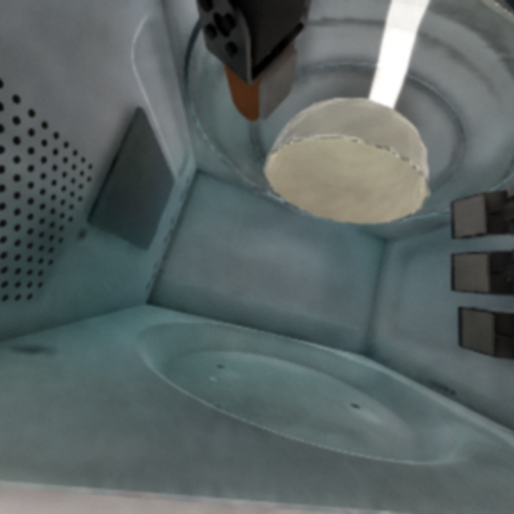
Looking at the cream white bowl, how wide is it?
9.0 cm
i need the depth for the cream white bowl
19.8 cm
